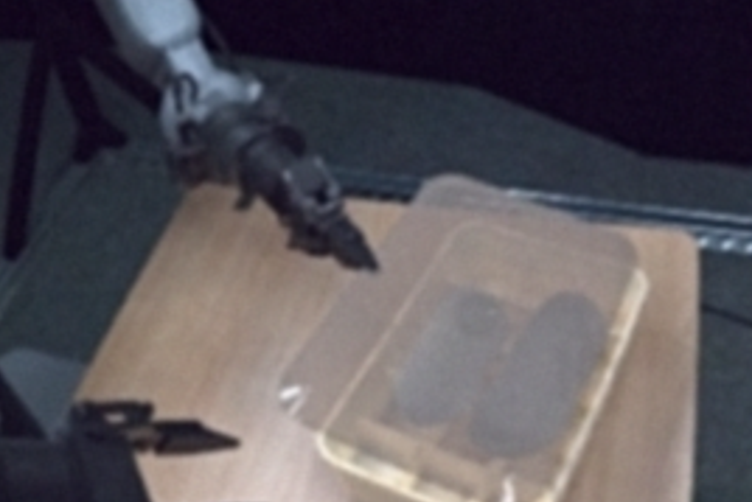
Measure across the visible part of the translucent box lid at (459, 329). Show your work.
Actual size ≈ 19.6 cm
Endpoints: (351, 283), (588, 384)
Apparent size = √((588 − 351)² + (384 − 283)²) = 258 px
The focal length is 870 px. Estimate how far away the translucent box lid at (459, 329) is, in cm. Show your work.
Depth = focal length × actual size / apparent size = 870 × 19.6 / 258 = 66.1 cm
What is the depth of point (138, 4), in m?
0.80
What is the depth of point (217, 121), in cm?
78.5
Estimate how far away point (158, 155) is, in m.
1.98
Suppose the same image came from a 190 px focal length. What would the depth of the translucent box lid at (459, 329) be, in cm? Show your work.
Depth = focal length × actual size / apparent size = 190 × 19.6 / 258 = 14.4 cm
